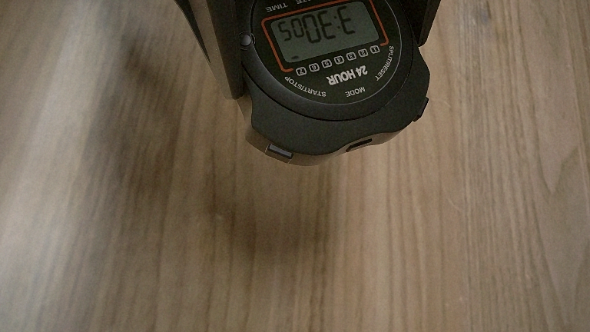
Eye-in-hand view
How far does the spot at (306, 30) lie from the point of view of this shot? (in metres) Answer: Close to 0.170 m.
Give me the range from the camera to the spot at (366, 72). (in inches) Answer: About 6.7 in.
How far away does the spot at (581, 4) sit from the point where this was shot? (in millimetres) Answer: Estimated at 395 mm.
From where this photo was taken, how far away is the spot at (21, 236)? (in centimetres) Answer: Approximately 22.1 cm.
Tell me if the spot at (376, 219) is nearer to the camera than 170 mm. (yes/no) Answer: No.
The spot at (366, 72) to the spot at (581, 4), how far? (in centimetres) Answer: It comes to 29.4 cm.
